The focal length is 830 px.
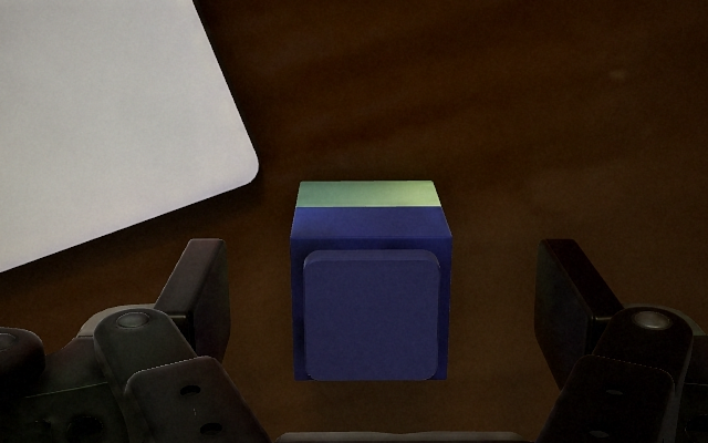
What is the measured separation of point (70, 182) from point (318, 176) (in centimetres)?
5.7

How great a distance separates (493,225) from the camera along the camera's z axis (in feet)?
0.663

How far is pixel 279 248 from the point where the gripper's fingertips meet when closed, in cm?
3.7

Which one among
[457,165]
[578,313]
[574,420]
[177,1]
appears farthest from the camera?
[457,165]

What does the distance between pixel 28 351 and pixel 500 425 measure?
0.458 feet

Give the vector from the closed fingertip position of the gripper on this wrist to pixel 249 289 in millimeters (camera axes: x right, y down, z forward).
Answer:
(-32, 6, 32)

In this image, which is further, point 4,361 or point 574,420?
point 4,361

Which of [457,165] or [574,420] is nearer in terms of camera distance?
[574,420]

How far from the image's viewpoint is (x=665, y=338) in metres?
0.118

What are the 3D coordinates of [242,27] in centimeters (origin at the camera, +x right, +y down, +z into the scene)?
(-2.5, -4.4, 18.6)

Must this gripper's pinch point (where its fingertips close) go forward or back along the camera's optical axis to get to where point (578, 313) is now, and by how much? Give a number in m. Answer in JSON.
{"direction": "back", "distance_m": 0.037}

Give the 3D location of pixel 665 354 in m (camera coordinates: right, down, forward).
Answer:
(0.043, 0.018, 0.113)

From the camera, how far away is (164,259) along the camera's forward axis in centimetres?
20.4

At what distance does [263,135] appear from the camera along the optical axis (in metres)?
0.194

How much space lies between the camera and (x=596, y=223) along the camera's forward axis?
20.2cm

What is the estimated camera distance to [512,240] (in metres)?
0.203

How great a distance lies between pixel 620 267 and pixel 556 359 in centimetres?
6.3

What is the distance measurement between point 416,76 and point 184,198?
60 millimetres

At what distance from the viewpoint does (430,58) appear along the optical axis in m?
0.189

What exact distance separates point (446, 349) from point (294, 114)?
6.5 cm

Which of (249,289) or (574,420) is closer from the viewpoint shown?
(574,420)

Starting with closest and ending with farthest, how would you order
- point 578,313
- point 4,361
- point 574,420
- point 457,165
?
point 574,420 < point 4,361 < point 578,313 < point 457,165

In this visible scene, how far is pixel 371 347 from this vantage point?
16.3cm

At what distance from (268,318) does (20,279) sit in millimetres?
62

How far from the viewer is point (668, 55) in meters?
0.189

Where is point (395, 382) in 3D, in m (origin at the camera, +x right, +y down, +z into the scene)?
(0.011, 0.042, 0.216)

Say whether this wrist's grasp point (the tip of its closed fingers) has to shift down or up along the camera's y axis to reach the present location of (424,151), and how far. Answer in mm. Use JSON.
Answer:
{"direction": "up", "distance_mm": 27}
